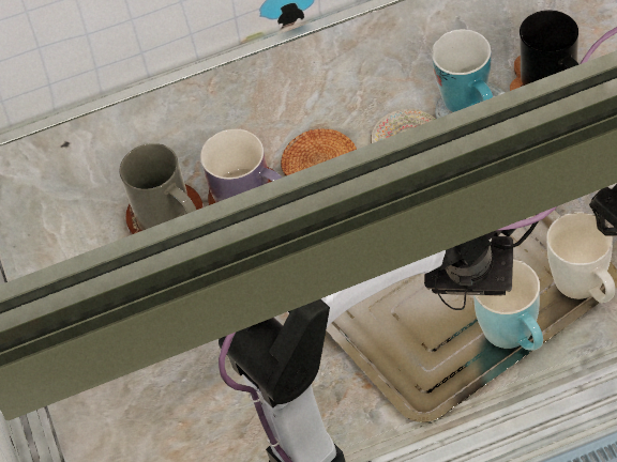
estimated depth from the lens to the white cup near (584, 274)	2.1 m
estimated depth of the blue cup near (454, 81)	2.3 m
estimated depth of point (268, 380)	1.7 m
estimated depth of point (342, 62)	2.4 m
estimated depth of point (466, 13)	2.5 m
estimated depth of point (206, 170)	2.2 m
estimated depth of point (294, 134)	2.4 m
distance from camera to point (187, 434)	2.1 m
